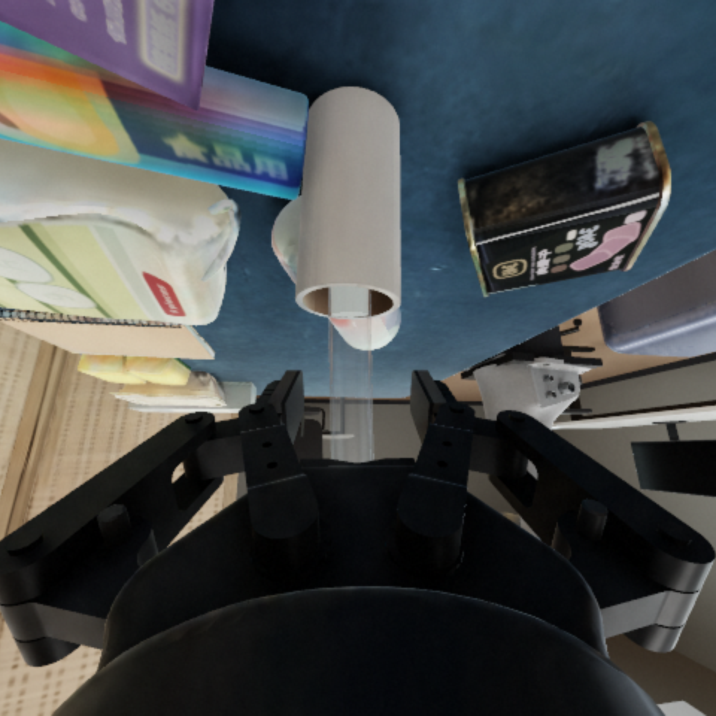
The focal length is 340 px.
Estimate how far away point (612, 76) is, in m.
0.15
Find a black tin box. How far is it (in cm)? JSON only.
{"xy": [598, 214], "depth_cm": 17.1}
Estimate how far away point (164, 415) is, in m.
0.94
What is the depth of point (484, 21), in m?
0.13
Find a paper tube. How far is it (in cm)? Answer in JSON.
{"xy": [360, 234], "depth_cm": 13.8}
